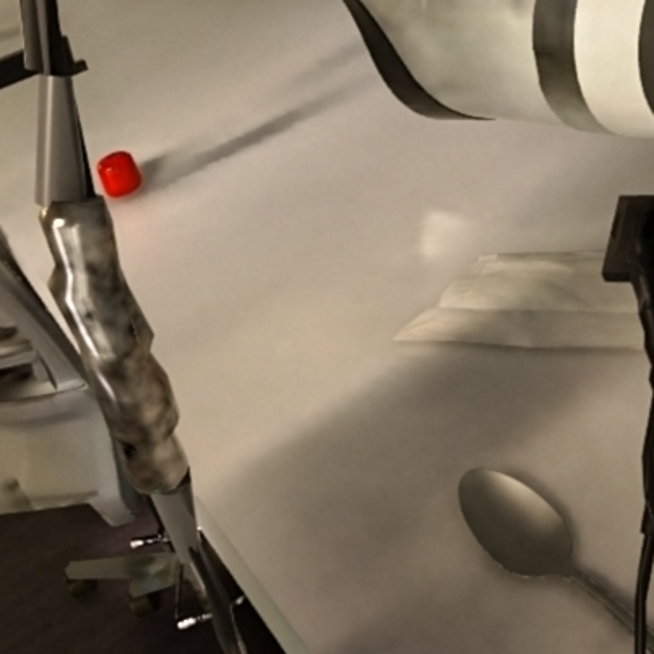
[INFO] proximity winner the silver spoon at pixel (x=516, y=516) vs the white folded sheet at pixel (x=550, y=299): the silver spoon
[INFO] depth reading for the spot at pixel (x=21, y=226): 123.4 centimetres
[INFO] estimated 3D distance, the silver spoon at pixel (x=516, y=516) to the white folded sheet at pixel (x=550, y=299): 23.2 centimetres
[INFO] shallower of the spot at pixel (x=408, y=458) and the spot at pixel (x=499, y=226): the spot at pixel (x=408, y=458)
